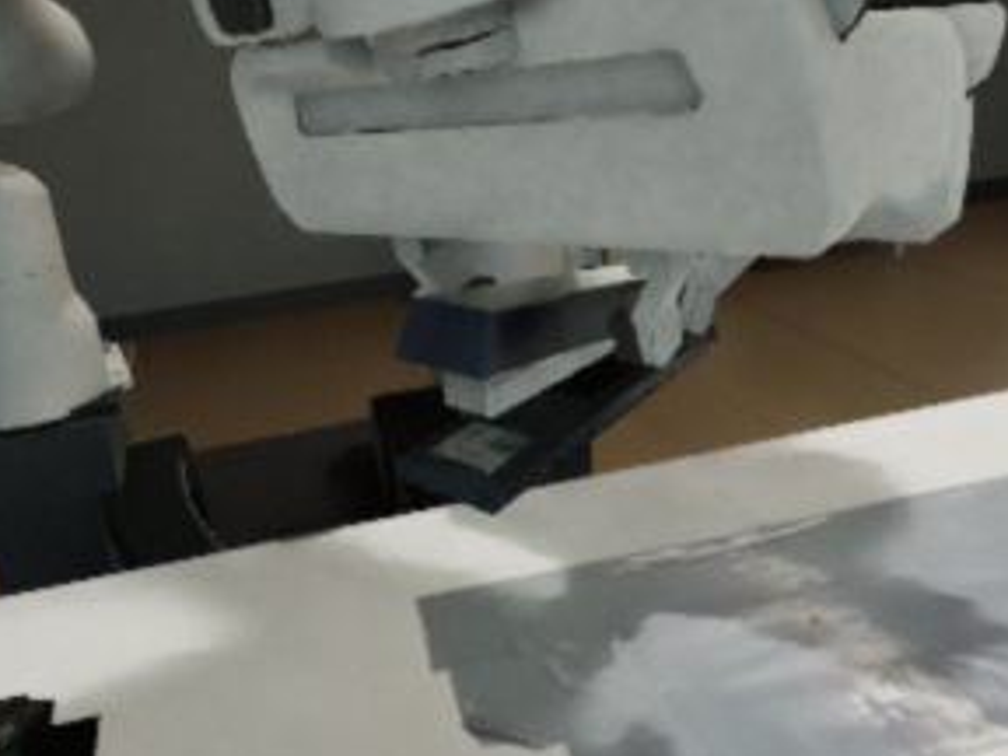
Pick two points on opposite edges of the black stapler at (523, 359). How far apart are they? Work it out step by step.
Physical span ~ 6.9 cm
Opposite edges: (467, 287), (587, 442)
Span in pixels = sqrt((587 - 467)**2 + (442 - 287)**2) = 196 px
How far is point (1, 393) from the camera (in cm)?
83.2
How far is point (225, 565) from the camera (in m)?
0.41
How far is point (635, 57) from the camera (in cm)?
20.9
